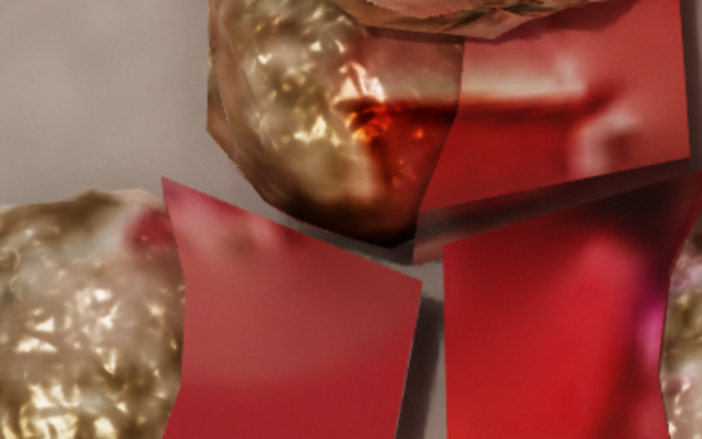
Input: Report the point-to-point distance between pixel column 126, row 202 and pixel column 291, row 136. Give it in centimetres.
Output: 3
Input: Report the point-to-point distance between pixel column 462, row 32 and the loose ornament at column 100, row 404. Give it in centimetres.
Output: 9
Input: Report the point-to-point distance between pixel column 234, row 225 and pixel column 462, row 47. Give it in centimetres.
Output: 5
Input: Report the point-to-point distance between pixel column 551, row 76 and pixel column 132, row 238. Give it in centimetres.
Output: 8
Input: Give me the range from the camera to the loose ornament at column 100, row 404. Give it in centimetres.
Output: 75
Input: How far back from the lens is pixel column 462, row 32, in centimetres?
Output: 76
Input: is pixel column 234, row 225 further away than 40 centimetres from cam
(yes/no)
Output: Yes.
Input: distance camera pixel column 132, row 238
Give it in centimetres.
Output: 76
